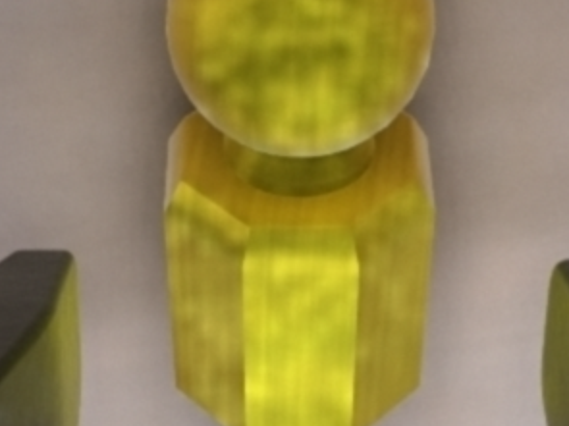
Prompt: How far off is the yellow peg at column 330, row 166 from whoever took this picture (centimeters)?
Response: 11.9 centimeters

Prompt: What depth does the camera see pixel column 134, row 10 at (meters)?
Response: 0.127 meters

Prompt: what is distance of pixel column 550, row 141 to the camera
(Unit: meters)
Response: 0.137 meters

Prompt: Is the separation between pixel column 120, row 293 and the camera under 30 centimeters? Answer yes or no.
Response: yes

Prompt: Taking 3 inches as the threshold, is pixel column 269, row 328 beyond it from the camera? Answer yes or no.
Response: yes

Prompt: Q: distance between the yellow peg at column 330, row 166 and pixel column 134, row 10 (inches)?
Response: 0.8 inches

